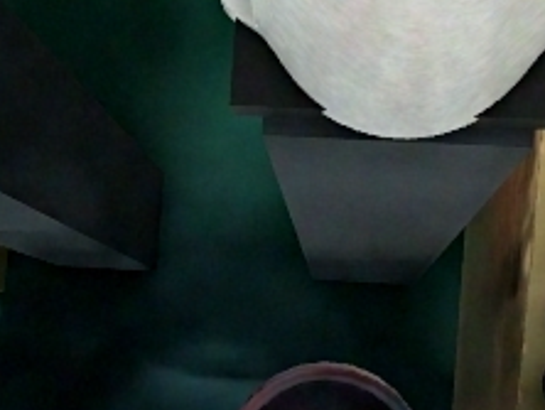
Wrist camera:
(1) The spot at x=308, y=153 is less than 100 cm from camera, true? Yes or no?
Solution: Yes.
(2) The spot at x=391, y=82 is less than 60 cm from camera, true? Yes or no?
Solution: Yes.
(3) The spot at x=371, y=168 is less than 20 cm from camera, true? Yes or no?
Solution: No.
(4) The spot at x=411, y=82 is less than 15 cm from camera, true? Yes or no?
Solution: No.
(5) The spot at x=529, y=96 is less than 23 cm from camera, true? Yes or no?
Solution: No.
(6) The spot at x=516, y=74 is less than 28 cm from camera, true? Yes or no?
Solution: No.
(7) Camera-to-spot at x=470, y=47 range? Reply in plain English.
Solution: Approximately 33.3 cm.
